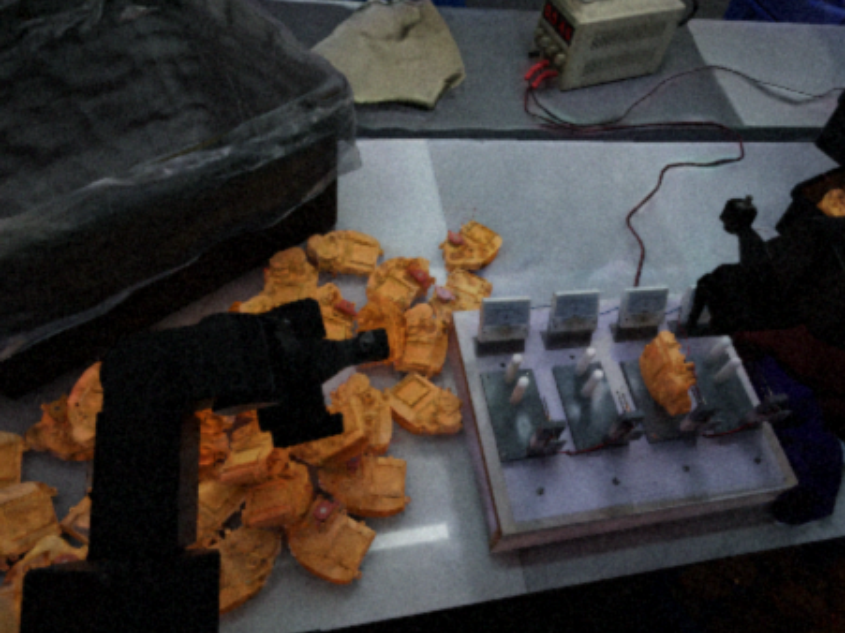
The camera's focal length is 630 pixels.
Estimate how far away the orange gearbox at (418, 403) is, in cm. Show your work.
True size ≈ 9.4 cm
Edges: (389, 403), (462, 403)
Size in pixels = 462 − 389 = 73 px
Distance = focal length × true size / size in pixels = 630 × 9.4 / 73 = 81.1 cm
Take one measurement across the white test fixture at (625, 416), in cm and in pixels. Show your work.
True size ≈ 31.6 cm
Edges: (604, 299), (646, 524)
Size in pixels = √((646 − 604)² + (524 − 299)²) = 229 px
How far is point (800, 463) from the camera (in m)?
0.830
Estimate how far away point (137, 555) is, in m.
0.426
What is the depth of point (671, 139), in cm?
126.2
